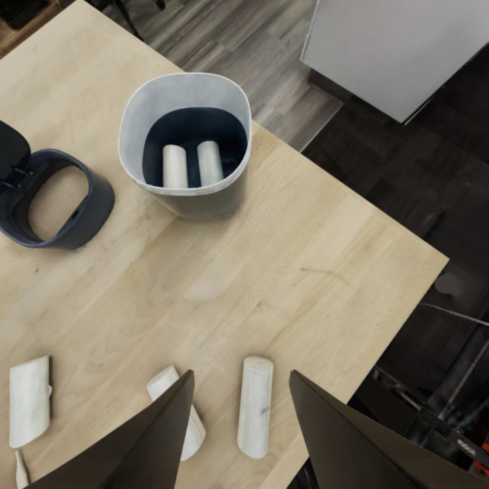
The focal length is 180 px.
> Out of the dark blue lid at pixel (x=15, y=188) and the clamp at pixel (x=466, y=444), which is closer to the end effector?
the clamp
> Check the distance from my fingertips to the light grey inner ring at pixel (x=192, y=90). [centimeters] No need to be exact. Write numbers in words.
twenty-seven centimetres
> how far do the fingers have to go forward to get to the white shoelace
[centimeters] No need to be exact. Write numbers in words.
four centimetres
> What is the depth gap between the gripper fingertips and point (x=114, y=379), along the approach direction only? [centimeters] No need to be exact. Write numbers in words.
nine centimetres
